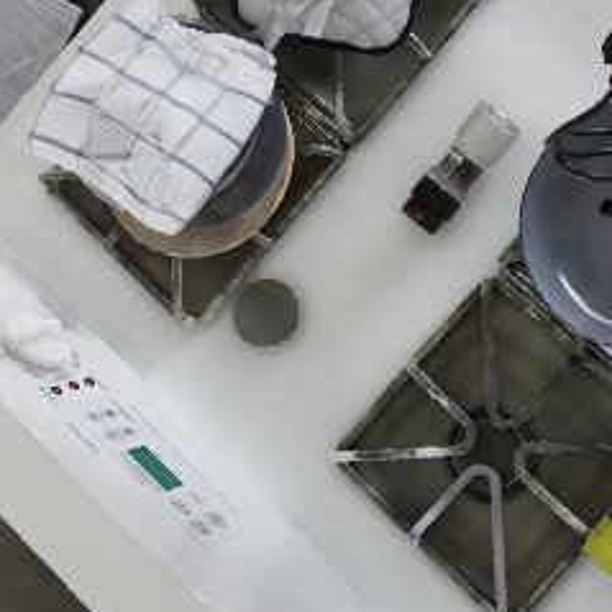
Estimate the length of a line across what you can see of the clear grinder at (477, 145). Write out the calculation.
True size ≈ 8.1 cm
Edge pixels: (443, 187), (504, 114)
Size in the image = sqrt((504 - 443)^2 + (187 - 114)^2) = 95 px
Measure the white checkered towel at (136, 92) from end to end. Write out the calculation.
True size ≈ 15.2 cm
Edge pixels: (72, 51), (235, 156)
Size in the image = sqrt((235 - 72)^2 + (156 - 51)^2) = 194 px
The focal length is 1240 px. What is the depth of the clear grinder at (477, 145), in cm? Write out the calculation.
Distance = focal length * true size / size in the image = 1240 * 8.1 / 95 = 105.7 cm
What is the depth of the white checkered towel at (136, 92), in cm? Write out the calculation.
Distance = focal length * true size / size in the image = 1240 * 15.2 / 194 = 97.2 cm
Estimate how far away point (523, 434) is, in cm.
107.5
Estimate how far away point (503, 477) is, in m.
1.052
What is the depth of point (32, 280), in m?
1.008
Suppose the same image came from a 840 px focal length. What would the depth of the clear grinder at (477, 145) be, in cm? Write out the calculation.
Distance = focal length * true size / size in the image = 840 * 8.1 / 95 = 71.6 cm
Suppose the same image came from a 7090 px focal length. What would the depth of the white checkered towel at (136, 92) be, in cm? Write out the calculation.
Distance = focal length * true size / size in the image = 7090 * 15.2 / 194 = 555.5 cm
